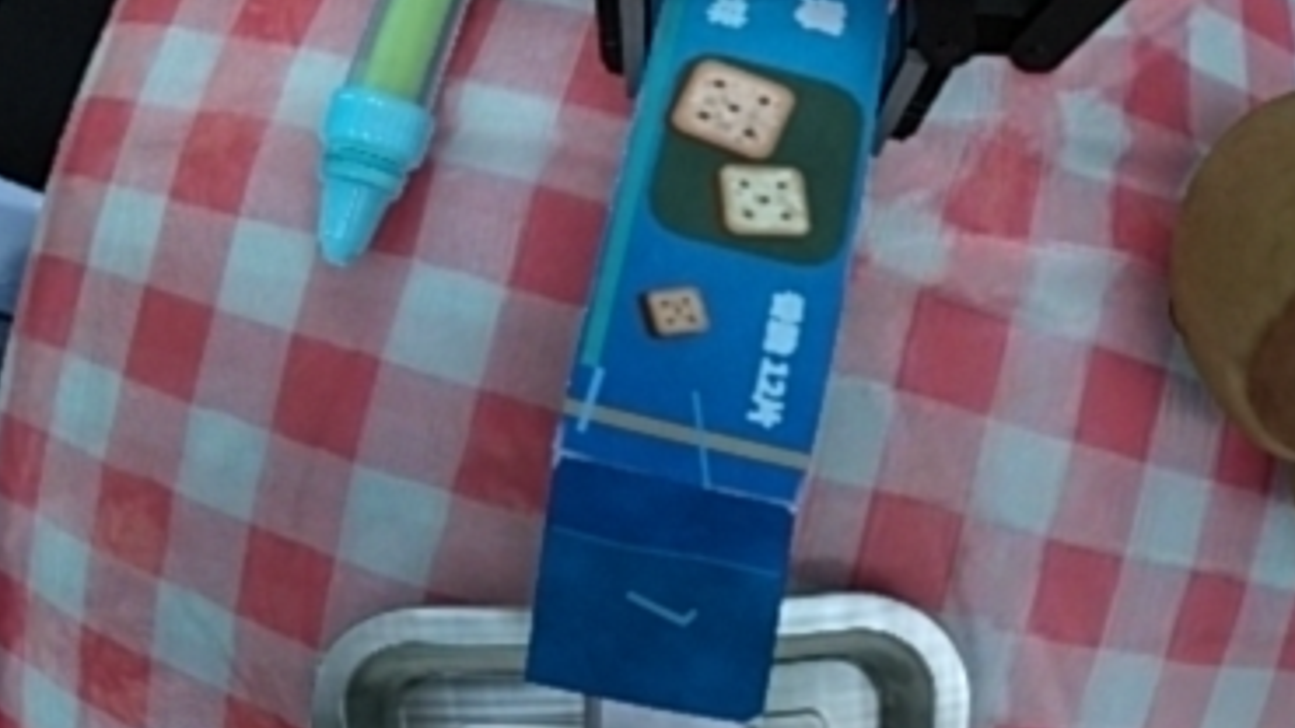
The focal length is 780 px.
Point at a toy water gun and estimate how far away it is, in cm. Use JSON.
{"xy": [414, 22], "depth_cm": 19.8}
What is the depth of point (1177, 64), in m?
0.223
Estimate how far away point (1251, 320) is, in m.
0.152
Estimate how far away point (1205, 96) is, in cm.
22.1
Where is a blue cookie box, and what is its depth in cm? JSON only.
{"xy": [747, 197], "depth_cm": 16.1}
